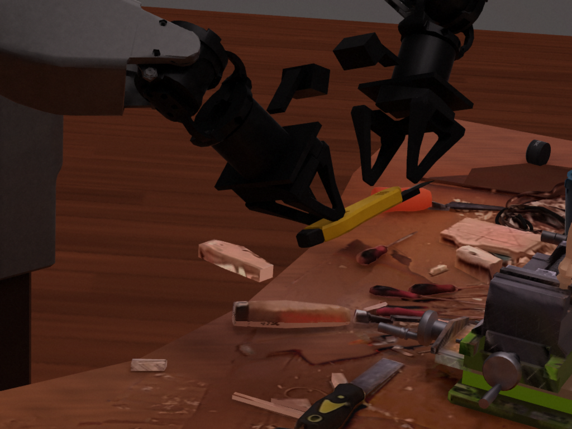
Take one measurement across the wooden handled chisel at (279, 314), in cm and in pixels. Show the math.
Physical size ≈ 12.5 cm
Edge pixels: (231, 314), (350, 314)
Size in pixels = 350 - 231 = 119 px
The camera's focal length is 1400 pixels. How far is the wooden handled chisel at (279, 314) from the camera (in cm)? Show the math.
Distance = focal length * physical size / size in pixels = 1400 * 12.5 / 119 = 147.1 cm
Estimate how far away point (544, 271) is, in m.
1.340
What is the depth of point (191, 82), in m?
1.184
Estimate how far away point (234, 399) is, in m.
1.303
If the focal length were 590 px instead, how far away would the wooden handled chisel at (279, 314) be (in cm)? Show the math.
Distance = focal length * physical size / size in pixels = 590 * 12.5 / 119 = 62.0 cm
